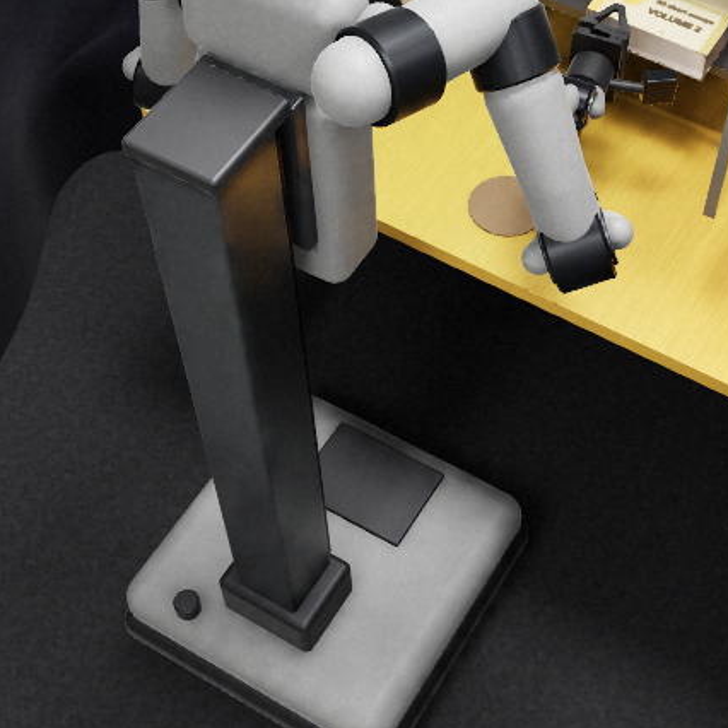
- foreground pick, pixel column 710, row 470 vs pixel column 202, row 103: pixel column 202, row 103
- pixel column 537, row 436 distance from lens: 8 feet
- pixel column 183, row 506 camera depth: 8 feet
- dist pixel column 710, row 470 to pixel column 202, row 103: 5 feet
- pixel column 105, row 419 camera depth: 9 feet
